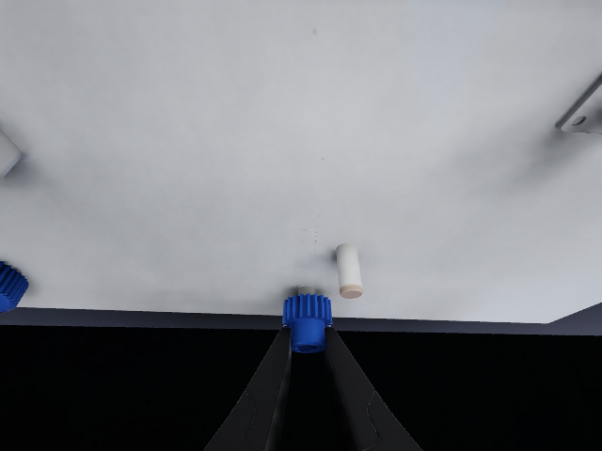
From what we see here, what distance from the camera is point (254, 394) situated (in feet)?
0.284

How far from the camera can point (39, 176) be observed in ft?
0.245

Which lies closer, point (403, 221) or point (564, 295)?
point (403, 221)

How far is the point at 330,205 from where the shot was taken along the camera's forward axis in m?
0.084

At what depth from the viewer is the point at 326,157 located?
70 millimetres

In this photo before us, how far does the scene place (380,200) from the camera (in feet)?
0.271

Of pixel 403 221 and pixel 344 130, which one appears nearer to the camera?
pixel 344 130

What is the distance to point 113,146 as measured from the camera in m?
0.067

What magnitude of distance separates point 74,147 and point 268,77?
0.051 meters

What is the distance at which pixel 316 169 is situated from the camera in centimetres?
7.3

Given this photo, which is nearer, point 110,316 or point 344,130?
point 344,130

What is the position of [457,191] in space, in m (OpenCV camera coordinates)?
(0.044, -0.010, 0.079)

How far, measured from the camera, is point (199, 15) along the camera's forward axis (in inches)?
1.81

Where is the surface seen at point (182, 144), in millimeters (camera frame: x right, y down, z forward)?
(-28, -19, 66)

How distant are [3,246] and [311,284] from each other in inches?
4.67

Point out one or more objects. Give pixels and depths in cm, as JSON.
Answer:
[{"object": "small blue gear", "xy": [300, 311], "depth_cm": 11.7}]
